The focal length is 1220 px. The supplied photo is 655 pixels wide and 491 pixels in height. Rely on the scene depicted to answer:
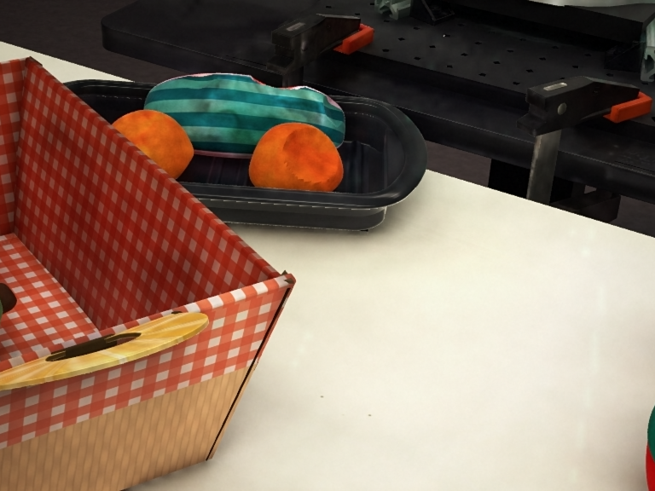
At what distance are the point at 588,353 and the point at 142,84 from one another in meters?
0.357

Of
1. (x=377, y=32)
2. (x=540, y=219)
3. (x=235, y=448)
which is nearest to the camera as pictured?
(x=235, y=448)

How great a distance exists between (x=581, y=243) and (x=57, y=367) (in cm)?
40.1

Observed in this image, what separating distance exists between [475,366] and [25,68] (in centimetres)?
28.6

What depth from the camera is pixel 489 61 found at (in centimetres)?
87.2

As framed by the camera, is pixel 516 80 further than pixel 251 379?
Yes

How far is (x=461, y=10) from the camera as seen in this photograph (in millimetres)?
955

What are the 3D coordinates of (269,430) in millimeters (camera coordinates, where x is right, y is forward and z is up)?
(-26, 551, -83)

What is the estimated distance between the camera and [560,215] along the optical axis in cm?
74.8

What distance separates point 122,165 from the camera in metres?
0.575

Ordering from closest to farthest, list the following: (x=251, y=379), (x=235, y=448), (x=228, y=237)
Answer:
(x=228, y=237), (x=235, y=448), (x=251, y=379)

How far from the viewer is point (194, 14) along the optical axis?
3.156 feet

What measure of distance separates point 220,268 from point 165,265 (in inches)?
1.78

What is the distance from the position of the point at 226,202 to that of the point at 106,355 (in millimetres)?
307

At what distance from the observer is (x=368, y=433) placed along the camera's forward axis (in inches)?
21.77

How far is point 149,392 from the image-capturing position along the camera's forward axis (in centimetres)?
47.3

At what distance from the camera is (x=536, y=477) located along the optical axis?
53.2 centimetres

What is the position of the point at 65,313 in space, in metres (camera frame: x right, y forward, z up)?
(-0.130, 0.609, -0.034)

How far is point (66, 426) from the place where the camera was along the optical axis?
0.459 meters

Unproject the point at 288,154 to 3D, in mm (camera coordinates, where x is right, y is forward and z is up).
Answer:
(-23, 726, 54)

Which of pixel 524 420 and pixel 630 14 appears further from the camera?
pixel 630 14

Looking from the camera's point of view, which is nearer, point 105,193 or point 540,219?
point 105,193

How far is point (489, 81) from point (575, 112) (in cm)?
9.2
